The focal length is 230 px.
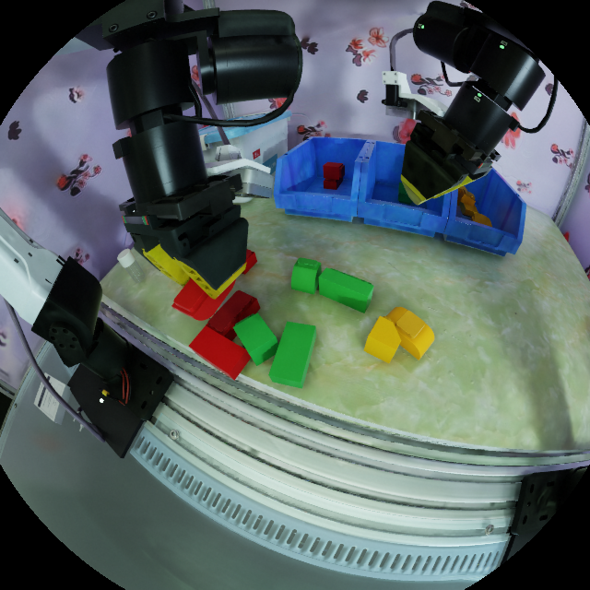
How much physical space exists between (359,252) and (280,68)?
11.24 inches

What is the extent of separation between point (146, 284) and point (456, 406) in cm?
49.0

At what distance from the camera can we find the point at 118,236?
1.534ft

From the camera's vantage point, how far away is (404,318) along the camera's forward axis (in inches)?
9.28

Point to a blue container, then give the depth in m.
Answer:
(303, 171), 0.471 m

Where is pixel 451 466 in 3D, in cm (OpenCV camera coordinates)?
(15.0, 16.5, 14.6)

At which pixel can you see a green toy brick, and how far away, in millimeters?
[289,363], 219 millimeters

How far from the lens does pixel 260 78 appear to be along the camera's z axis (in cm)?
10.0

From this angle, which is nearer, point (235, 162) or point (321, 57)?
point (235, 162)

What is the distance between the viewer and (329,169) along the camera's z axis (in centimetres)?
47.2

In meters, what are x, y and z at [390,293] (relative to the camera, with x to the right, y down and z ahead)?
(0.125, -0.002, 0.291)

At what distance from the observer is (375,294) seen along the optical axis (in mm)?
293

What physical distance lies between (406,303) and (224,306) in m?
0.228

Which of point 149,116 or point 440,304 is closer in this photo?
point 149,116

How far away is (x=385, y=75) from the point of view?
0.484 ft

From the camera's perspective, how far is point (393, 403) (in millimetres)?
201

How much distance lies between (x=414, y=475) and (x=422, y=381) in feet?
0.327

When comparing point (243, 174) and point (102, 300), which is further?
point (102, 300)

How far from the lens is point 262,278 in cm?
33.4

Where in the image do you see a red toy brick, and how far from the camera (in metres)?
(218, 349), 0.236 metres
